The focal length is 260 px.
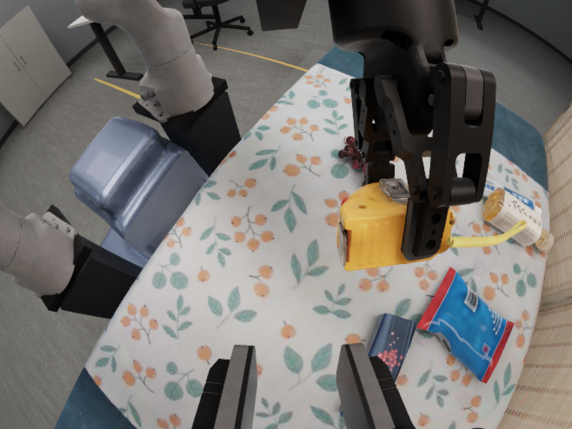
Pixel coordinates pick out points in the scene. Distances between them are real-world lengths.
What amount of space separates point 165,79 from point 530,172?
2.914 feet

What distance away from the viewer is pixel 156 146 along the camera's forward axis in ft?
1.79

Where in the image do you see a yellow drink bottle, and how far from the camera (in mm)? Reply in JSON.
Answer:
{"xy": [510, 213], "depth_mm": 363}

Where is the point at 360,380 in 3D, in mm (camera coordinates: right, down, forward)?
(22, 48, 63)

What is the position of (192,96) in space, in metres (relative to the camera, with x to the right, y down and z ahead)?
(-0.207, -0.263, 0.525)

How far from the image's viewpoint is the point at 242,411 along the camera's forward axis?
2.12 inches

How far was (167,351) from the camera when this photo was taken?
360mm

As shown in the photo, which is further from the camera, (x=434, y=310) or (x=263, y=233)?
(x=263, y=233)

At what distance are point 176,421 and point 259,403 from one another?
14.9 cm

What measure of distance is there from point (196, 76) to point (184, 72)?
3.7 cm

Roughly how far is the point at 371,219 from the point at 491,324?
38.2 cm

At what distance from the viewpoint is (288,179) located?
481 mm

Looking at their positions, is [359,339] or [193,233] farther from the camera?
[193,233]

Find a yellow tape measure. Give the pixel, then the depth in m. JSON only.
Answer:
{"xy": [382, 207], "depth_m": 0.144}

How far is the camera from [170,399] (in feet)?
1.07

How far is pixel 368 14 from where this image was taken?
9.5 centimetres

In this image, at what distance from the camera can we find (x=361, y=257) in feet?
0.47

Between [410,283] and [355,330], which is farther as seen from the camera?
[410,283]

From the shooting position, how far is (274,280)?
40.4 centimetres
